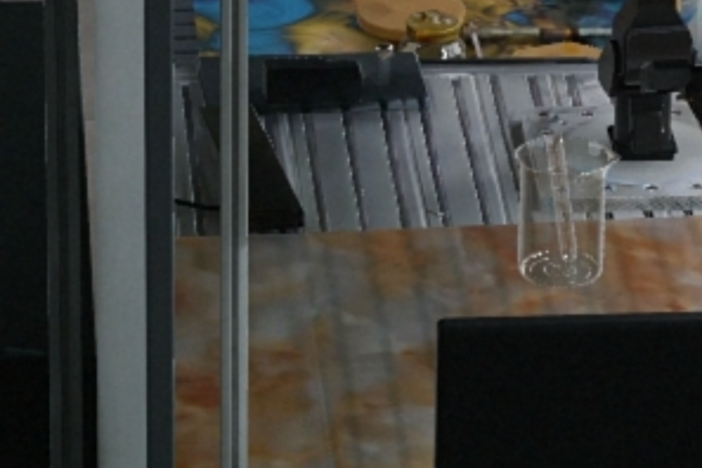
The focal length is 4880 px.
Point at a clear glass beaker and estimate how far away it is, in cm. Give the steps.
Pixel: (547, 211)
Edge pixels: (567, 135), (567, 287)
Apparent size = 287 - 135 = 152 px
Physical size ≈ 14.8 cm
Depth = focal length * physical size / apparent size = 4880 * 14.8 / 152 = 475.2 cm
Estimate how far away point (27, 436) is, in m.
4.625
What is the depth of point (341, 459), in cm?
431.2
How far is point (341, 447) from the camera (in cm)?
433.2
